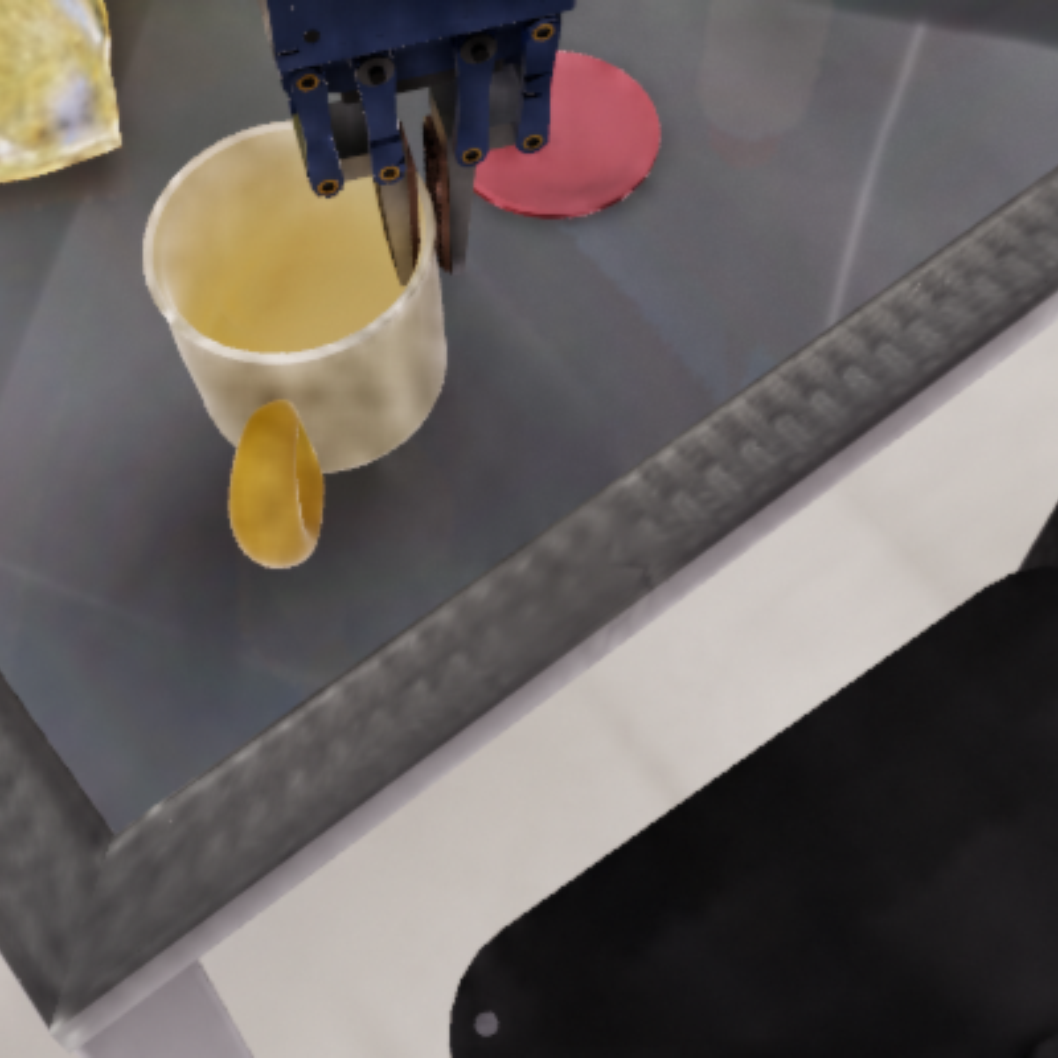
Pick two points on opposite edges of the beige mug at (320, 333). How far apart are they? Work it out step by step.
True size ≈ 11.5 cm
Edge pixels: (250, 129), (365, 462)
Apparent size = sqrt((365 - 250)^2 + (462 - 129)^2) = 352 px
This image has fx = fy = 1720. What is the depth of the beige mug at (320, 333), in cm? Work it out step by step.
Distance from the camera = focal length * true size / apparent size = 1720 * 11.5 / 352 = 56.2 cm
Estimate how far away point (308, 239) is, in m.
0.604
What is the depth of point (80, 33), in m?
0.742
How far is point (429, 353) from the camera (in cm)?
56.1
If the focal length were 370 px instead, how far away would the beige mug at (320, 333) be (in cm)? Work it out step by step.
Distance from the camera = focal length * true size / apparent size = 370 * 11.5 / 352 = 12.1 cm
